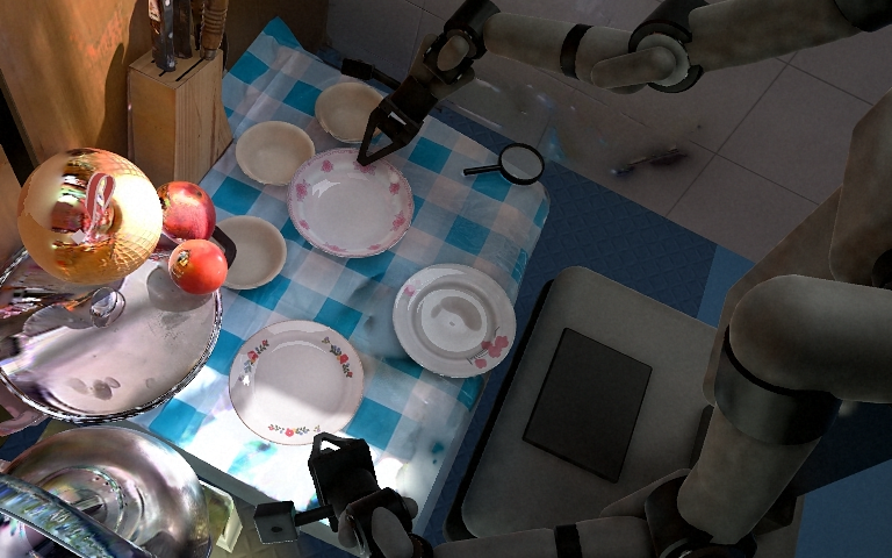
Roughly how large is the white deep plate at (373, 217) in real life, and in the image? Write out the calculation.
Physical size ≈ 17.7 cm
Edges: (287, 202), (413, 202)
Size in pixels = 413 − 287 = 126 px
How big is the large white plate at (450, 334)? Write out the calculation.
Physical size ≈ 17.5 cm
Edges: (392, 320), (515, 320)
Size in pixels = 515 − 392 = 123 px
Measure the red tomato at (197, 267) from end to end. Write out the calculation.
Physical size ≈ 6.8 cm
Edges: (168, 267), (227, 267)
Size in pixels = 227 − 168 = 59 px
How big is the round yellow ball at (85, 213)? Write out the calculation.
Physical size ≈ 15.3 cm
Edges: (38, 166), (139, 267)
Size in pixels = √((139 − 38)² + (267 − 166)²) = 143 px
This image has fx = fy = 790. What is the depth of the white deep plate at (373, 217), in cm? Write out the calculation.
Depth = focal length × physical size ÷ size in pixels = 790 × 17.7 ÷ 126 = 111.0 cm
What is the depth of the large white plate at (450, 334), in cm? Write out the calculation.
Depth = focal length × physical size ÷ size in pixels = 790 × 17.5 ÷ 123 = 112.4 cm
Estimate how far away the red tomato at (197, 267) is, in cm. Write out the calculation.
Depth = focal length × physical size ÷ size in pixels = 790 × 6.8 ÷ 59 = 91.1 cm
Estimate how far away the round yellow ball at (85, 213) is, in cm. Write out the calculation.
Depth = focal length × physical size ÷ size in pixels = 790 × 15.3 ÷ 143 = 84.5 cm
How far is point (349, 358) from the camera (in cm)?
105.4
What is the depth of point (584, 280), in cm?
127.6
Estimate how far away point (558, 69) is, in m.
0.960
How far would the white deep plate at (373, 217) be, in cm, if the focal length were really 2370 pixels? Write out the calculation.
Depth = focal length × physical size ÷ size in pixels = 2370 × 17.7 ÷ 126 = 332.9 cm
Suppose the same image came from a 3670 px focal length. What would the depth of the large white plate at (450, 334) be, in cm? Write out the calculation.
Depth = focal length × physical size ÷ size in pixels = 3670 × 17.5 ÷ 123 = 522.2 cm
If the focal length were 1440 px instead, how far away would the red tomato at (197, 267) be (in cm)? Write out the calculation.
Depth = focal length × physical size ÷ size in pixels = 1440 × 6.8 ÷ 59 = 166.0 cm
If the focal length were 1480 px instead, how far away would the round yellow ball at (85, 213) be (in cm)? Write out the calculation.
Depth = focal length × physical size ÷ size in pixels = 1480 × 15.3 ÷ 143 = 158.3 cm
